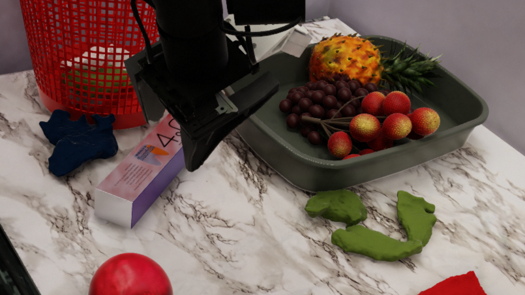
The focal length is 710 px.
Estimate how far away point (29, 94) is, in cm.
95.6
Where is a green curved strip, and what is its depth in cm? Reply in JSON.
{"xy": [419, 235], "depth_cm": 85.1}
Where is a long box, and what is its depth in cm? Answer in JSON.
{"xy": [129, 206], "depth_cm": 77.3}
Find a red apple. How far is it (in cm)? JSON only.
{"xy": [124, 293], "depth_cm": 63.7}
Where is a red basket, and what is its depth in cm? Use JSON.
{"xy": [55, 89], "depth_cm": 89.0}
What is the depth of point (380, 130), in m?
0.939
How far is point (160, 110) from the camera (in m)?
0.739
